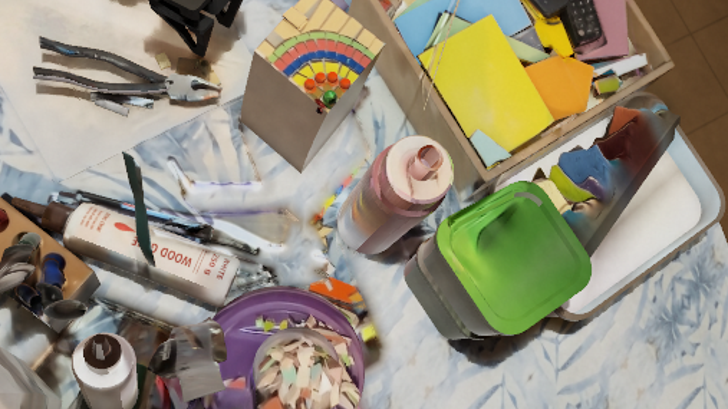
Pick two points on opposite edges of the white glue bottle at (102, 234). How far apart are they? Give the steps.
Actual size ≈ 25.5 cm
Opposite edges: (11, 199), (232, 284)
Apparent size = √((232 − 11)² + (284 − 199)²) = 237 px
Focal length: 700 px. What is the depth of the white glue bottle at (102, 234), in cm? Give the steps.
Distance = focal length × actual size ÷ apparent size = 700 × 25.5 ÷ 237 = 75.3 cm
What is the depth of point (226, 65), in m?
0.88
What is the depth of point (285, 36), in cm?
72.7
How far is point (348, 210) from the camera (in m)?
0.80
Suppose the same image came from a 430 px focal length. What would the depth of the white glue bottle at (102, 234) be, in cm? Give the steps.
Distance = focal length × actual size ÷ apparent size = 430 × 25.5 ÷ 237 = 46.3 cm
